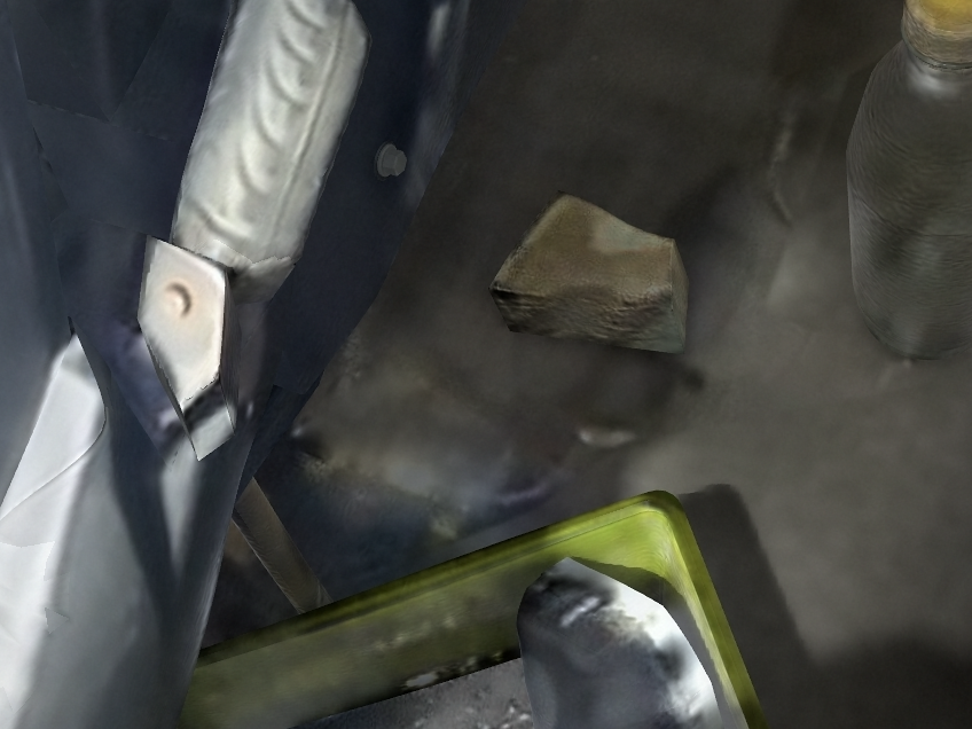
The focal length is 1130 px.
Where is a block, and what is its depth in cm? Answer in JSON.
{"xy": [616, 294], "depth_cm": 79.3}
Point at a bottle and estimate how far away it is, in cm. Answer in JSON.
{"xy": [970, 205], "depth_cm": 56.8}
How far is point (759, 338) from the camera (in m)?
0.827
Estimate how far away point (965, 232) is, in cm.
58.7
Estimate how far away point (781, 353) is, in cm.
81.7
